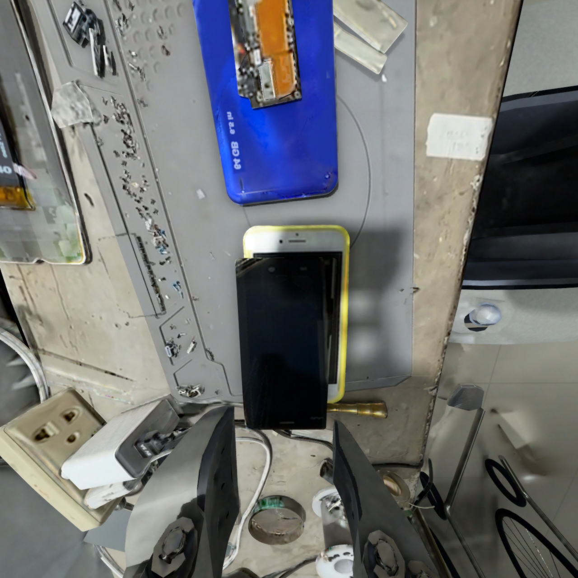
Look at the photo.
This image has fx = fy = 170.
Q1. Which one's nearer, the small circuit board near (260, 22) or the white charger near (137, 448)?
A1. the small circuit board

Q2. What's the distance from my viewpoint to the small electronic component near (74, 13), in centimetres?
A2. about 9.9cm

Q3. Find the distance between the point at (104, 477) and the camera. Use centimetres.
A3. about 12.3cm

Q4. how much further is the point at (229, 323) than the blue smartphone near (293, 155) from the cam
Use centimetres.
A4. about 3.9cm

